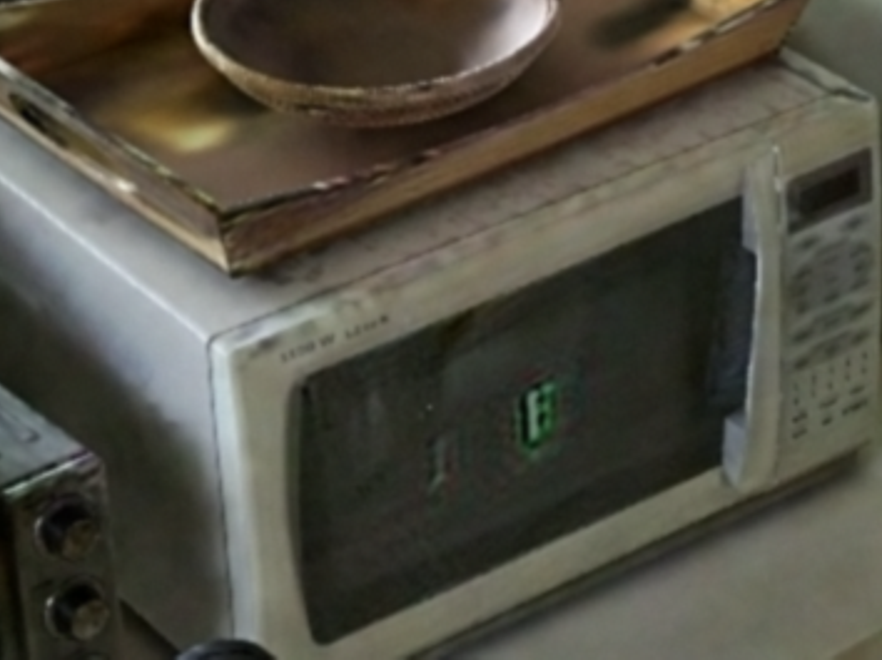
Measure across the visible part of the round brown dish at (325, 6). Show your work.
Real size ≈ 24.6 cm
Opposite edges: (192, 26), (557, 26)
Size in the image = 557 - 192 = 365 px
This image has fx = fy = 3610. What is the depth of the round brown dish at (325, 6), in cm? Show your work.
Distance = focal length * real size / size in the image = 3610 * 24.6 / 365 = 243.3 cm
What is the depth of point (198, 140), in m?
2.40
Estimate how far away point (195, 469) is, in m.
2.28
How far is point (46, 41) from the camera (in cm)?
249.0
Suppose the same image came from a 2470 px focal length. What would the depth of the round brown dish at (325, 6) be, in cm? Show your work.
Distance = focal length * real size / size in the image = 2470 * 24.6 / 365 = 166.5 cm
